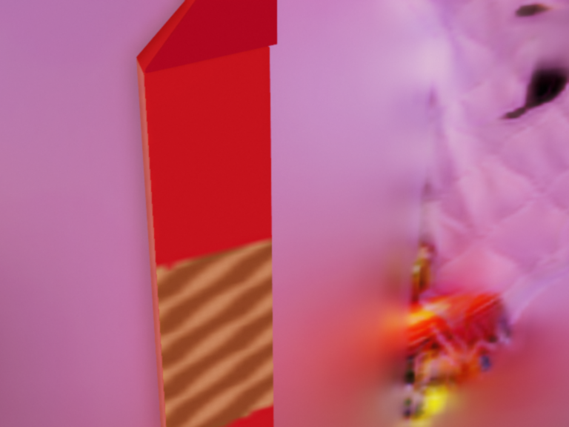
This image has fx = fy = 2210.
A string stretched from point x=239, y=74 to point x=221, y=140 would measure 2.2 cm.
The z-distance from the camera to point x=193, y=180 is 57.4 cm.
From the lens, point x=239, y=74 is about 55.4 cm away.
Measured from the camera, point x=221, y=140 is 56.8 cm away.
